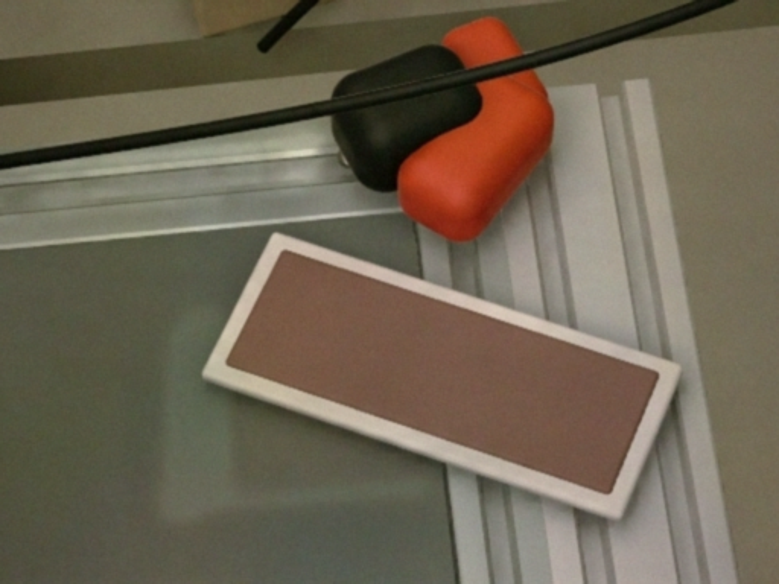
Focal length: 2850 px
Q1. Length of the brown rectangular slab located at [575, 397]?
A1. 149 mm

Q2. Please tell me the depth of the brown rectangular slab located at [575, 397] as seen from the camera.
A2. 942 mm

